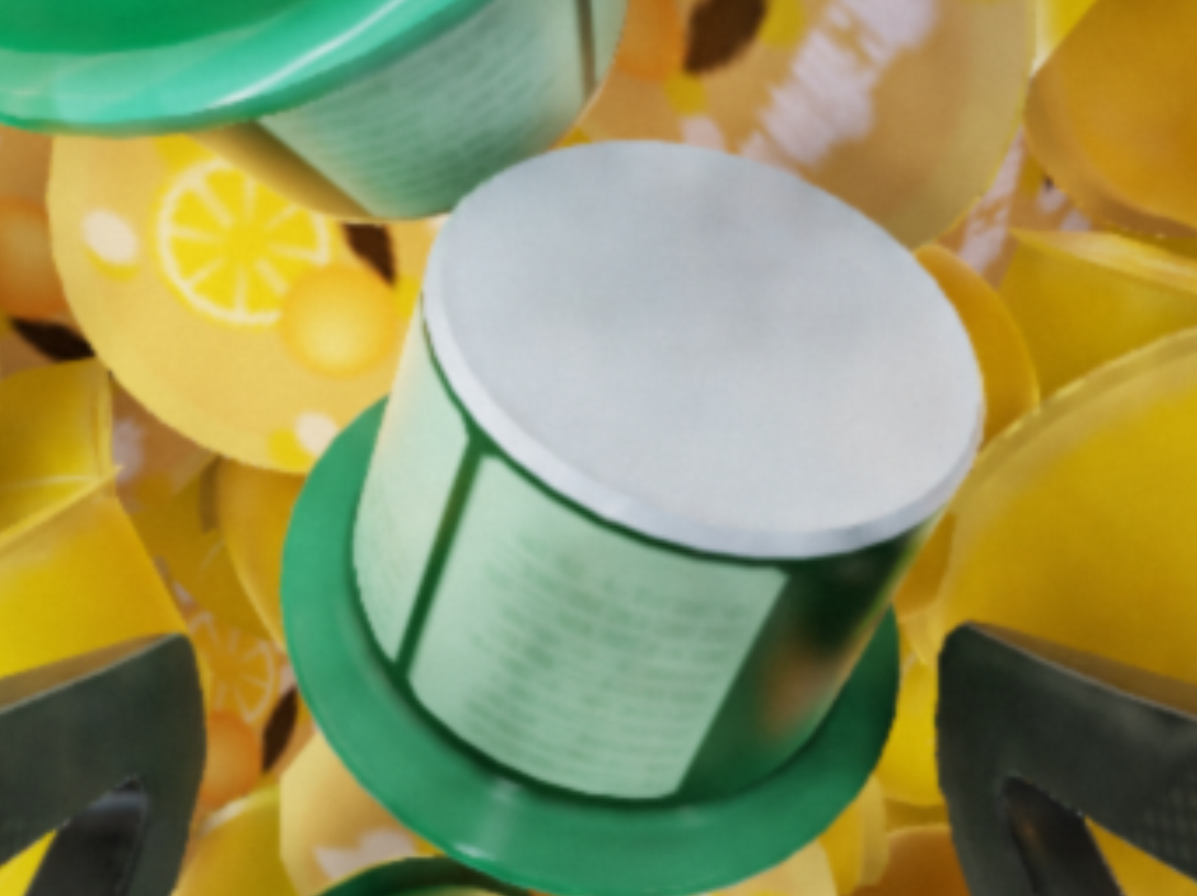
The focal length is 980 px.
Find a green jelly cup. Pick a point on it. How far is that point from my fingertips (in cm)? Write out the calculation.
Where the fingertips would meet: at (568, 684), depth ≈ 9.4 cm
Green jelly cup: at (670, 628), depth ≈ 6.2 cm
Forward = object depth - fingertip depth = 6.2 - 9.4 = -3.2 cm
Right of the fingertips ≈ 0.5 cm
Down from the fingertips ≈ -0.9 cm
Distance = √(forward² + right² + down²) = √((-3.2)² + 0.5² + (-0.9)²) = 3.4 cm
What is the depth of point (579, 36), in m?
0.070
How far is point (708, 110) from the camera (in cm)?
9.8
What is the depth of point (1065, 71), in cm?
10.6
